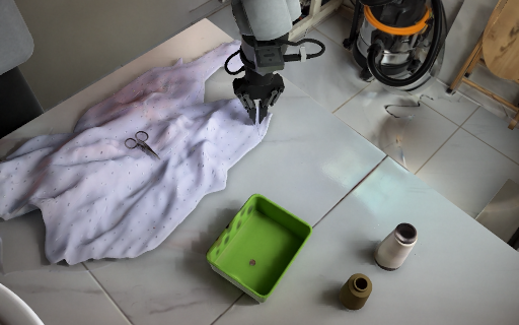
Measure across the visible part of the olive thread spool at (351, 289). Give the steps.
Real size ≈ 4.2 cm
Opposite edges: (343, 284), (367, 298)
Size in the image = √((367 - 343)² + (298 - 284)²) = 28 px
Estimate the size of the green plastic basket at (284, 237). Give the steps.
Real size ≈ 15.1 cm
Opposite edges: (232, 282), (283, 208)
Size in the image = √((283 - 232)² + (282 - 208)²) = 90 px
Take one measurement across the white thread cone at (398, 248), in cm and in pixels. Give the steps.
Real size ≈ 4.6 cm
Opposite edges: (386, 236), (406, 256)
Size in the image = √((406 - 386)² + (256 - 236)²) = 28 px
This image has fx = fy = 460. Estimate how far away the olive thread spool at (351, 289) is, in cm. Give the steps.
Depth = focal length × real size / size in the image = 460 × 4.2 / 28 = 69.0 cm
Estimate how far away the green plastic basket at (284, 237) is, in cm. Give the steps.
Depth = focal length × real size / size in the image = 460 × 15.1 / 90 = 77.2 cm
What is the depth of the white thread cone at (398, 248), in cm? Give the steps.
Depth = focal length × real size / size in the image = 460 × 4.6 / 28 = 75.6 cm
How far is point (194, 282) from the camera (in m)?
0.76
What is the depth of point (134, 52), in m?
2.28
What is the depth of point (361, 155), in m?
0.91
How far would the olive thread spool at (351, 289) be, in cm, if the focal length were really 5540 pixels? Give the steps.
Depth = focal length × real size / size in the image = 5540 × 4.2 / 28 = 831.0 cm
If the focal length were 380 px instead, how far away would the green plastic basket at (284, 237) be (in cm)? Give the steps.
Depth = focal length × real size / size in the image = 380 × 15.1 / 90 = 63.8 cm
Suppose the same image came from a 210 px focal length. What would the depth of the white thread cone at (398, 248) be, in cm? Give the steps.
Depth = focal length × real size / size in the image = 210 × 4.6 / 28 = 34.5 cm
